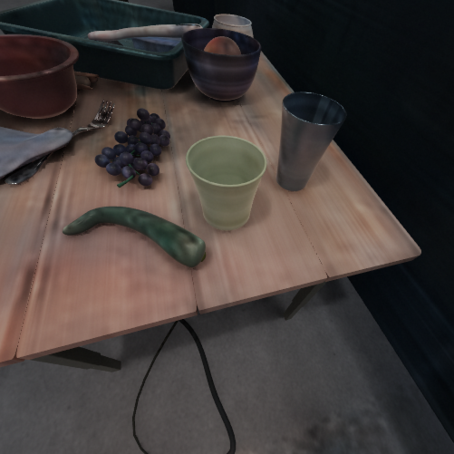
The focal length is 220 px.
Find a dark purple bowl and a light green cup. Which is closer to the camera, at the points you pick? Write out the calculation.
Dark purple bowl: at (227, 71), depth ~ 38.0 cm
Light green cup: at (232, 159), depth ~ 26.1 cm
Compare the depths: 26.1 < 38.0
Answer: light green cup
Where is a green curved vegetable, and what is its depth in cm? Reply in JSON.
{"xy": [188, 245], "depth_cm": 21.9}
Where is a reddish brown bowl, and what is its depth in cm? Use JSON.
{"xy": [8, 72], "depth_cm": 35.5}
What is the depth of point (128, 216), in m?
0.242
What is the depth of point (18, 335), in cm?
18.9
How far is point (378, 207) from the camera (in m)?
0.329
